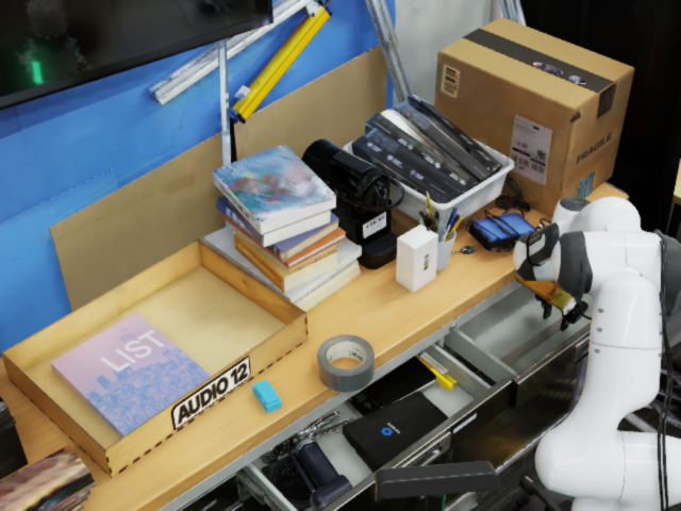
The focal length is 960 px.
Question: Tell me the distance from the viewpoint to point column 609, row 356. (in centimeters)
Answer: 148

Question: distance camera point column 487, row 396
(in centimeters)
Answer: 198

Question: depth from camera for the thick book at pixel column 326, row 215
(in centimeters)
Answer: 200

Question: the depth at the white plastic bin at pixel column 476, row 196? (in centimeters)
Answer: 220

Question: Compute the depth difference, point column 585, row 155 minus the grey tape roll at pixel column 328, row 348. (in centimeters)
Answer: 35

